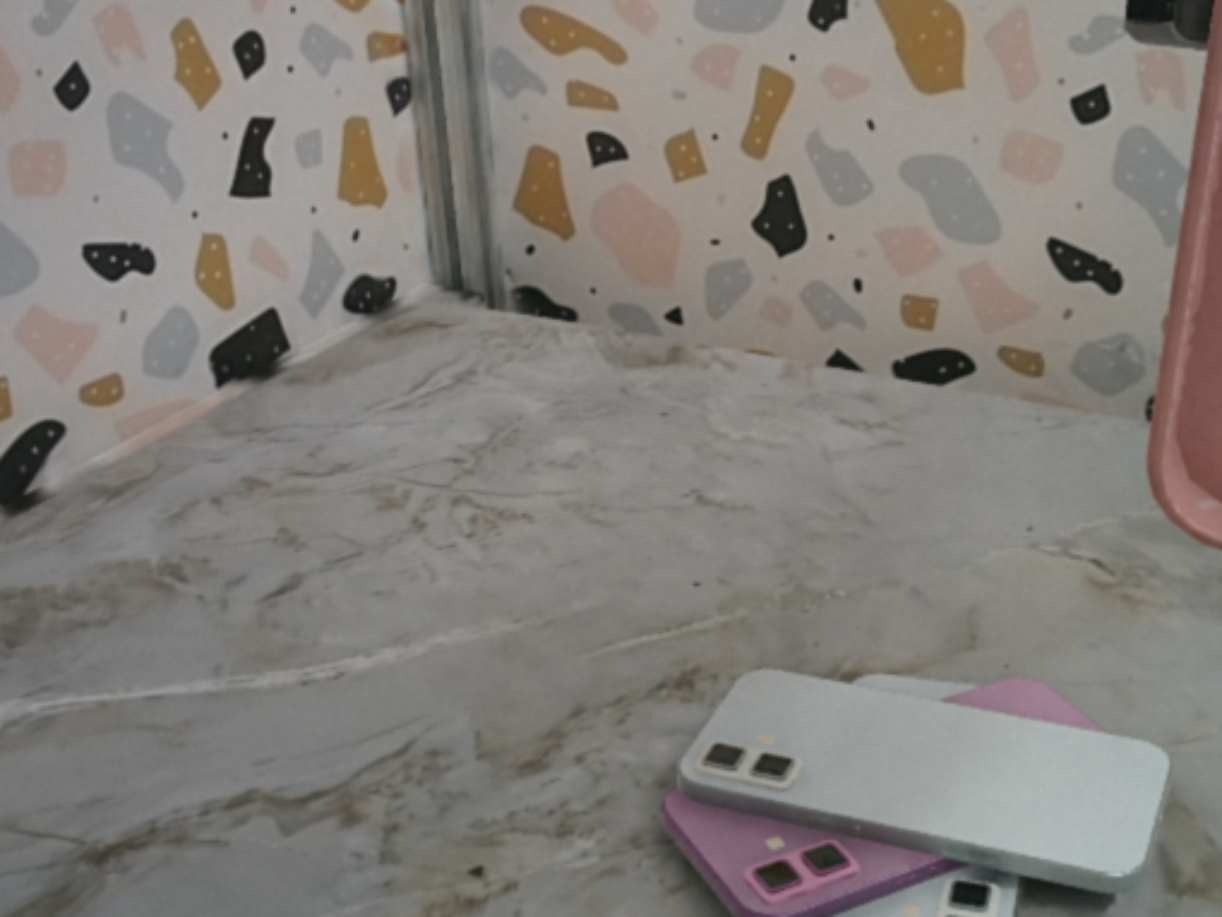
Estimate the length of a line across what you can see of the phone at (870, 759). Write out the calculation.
Physical span ≈ 14.7 cm
Opposite edges: (703, 723), (1159, 824)
Span in the image = √((1159 − 703)² + (824 − 723)²) = 467 px
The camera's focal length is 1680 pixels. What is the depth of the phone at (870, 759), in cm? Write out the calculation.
Distance = focal length × physical span / span in the image = 1680 × 14.7 / 467 = 52.9 cm
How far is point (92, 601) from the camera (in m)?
0.67
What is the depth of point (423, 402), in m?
0.84
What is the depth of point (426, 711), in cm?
59.5
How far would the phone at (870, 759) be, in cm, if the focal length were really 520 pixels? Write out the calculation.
Distance = focal length × physical span / span in the image = 520 × 14.7 / 467 = 16.4 cm
